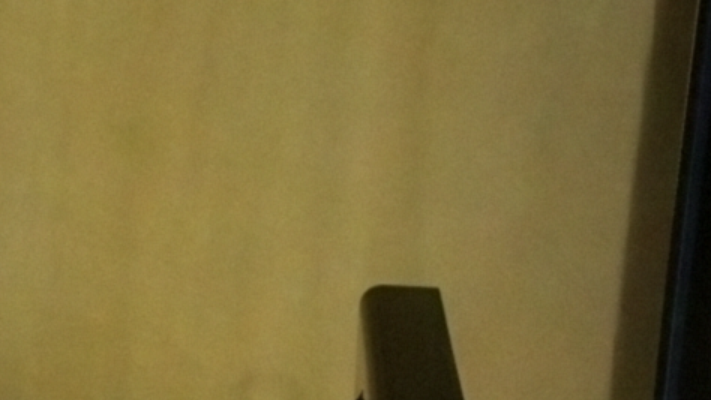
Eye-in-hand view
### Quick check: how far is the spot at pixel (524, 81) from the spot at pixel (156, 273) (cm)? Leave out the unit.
5.2

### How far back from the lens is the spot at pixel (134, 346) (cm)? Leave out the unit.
22.5

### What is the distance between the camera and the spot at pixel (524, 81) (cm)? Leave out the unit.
22.7

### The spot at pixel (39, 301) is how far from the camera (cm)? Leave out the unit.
22.0

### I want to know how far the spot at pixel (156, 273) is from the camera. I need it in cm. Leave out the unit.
22.2

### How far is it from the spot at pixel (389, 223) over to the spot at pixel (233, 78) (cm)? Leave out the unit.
2.9

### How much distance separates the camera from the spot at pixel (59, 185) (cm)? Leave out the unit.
21.5

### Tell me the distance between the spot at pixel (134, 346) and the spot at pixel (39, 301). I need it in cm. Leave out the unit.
1.4

